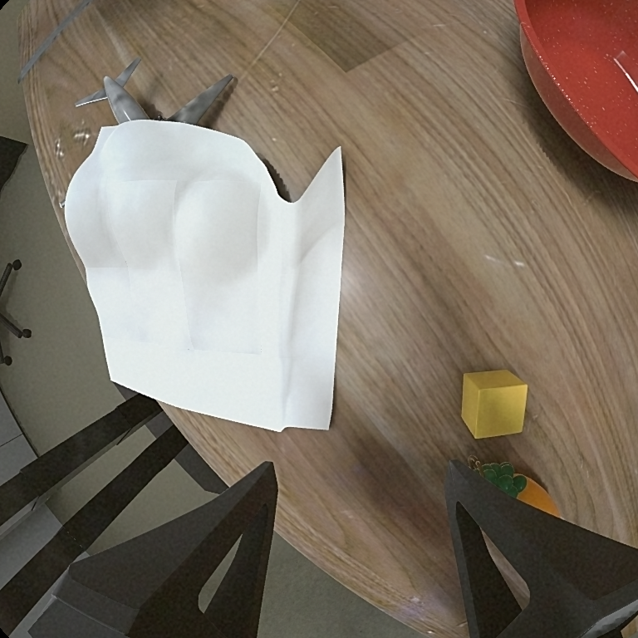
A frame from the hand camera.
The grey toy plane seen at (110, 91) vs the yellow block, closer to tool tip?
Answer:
the yellow block
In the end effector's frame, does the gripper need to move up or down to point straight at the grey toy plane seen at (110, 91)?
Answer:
up
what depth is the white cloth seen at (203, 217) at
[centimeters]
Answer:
approx. 12.9cm
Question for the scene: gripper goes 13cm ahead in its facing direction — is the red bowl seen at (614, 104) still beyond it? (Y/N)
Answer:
N
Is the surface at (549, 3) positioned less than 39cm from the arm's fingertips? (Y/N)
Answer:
Y
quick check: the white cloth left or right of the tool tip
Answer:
left
